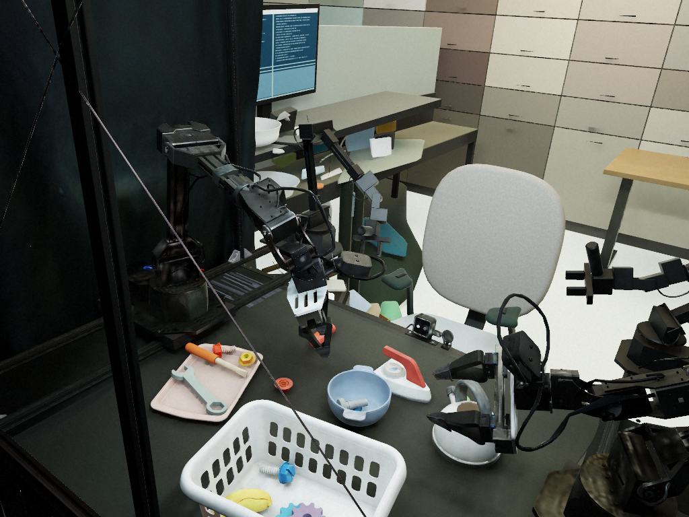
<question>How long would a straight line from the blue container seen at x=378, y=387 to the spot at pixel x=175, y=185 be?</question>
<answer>approximately 0.568 meters</answer>
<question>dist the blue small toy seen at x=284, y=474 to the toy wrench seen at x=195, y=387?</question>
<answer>approximately 0.288 meters</answer>
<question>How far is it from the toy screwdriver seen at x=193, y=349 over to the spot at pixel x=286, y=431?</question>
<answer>approximately 0.293 meters</answer>
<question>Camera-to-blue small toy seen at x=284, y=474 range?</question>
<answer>approximately 0.819 meters</answer>
